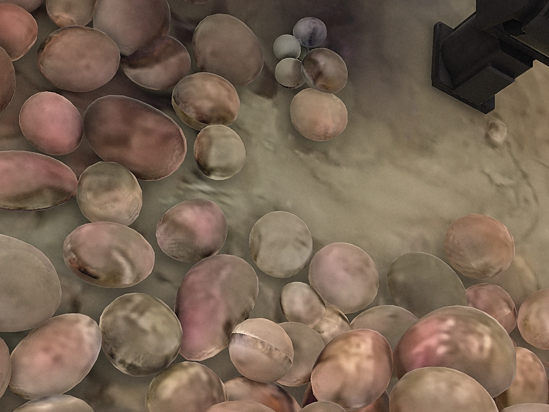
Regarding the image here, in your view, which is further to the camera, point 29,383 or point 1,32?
point 1,32

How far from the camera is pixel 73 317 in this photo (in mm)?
370

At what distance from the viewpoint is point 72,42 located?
0.421 meters

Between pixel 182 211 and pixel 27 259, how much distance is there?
0.097m

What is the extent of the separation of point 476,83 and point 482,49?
0.087ft

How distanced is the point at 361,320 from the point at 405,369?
80 mm

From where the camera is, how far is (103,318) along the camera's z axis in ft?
1.254

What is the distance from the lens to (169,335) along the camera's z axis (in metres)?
0.378

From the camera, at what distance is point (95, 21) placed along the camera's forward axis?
1.469ft

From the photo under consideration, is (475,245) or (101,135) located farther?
(475,245)

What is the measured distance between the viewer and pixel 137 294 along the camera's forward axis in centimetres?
38.6

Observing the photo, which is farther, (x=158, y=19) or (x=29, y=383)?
(x=158, y=19)

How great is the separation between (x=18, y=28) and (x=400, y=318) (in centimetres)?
27.6

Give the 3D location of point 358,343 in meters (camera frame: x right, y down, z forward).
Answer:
(0.043, 0.070, 0.385)

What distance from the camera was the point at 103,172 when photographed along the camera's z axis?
0.403 meters

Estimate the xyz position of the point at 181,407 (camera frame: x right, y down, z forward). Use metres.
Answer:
(-0.045, 0.097, 0.362)

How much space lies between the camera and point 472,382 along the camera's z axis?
352 mm
